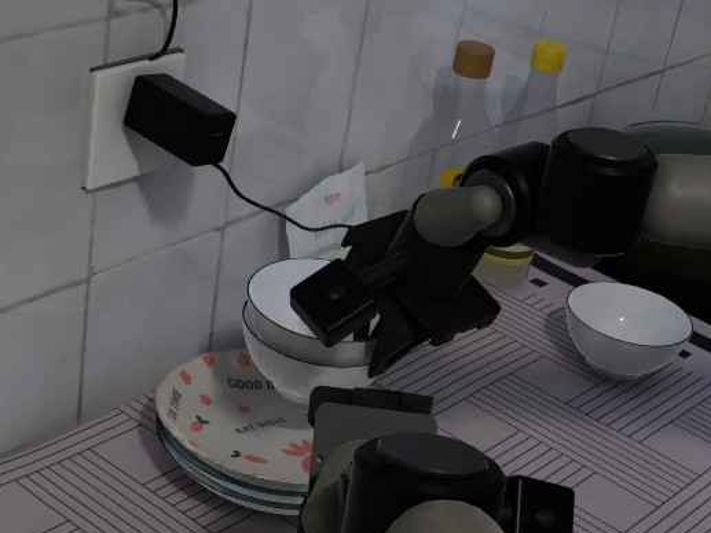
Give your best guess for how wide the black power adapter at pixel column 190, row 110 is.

4.8 cm.

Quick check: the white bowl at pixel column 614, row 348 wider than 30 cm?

No.

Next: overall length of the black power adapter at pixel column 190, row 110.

7.7 cm.

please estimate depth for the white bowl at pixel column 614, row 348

132.8 cm.

